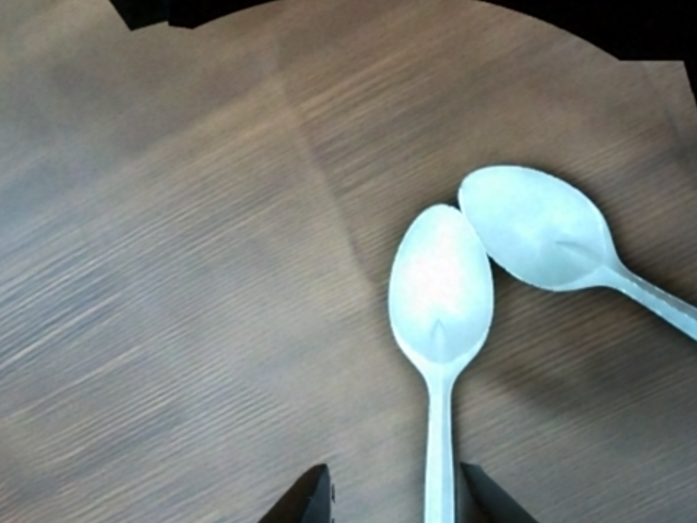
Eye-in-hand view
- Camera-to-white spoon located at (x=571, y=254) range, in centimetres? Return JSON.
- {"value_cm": 13.7}
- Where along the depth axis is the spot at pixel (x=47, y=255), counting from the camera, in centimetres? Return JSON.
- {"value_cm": 16.6}
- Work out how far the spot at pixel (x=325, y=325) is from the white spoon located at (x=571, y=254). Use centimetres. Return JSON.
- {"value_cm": 9.7}
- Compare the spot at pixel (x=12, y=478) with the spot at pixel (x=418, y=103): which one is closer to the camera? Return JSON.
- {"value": "spot at pixel (x=418, y=103)"}
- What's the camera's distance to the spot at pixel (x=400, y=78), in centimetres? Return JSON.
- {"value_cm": 14.3}
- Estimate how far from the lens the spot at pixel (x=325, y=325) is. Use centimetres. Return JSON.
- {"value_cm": 15.7}
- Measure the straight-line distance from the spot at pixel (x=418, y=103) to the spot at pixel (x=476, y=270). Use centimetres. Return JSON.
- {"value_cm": 6.7}
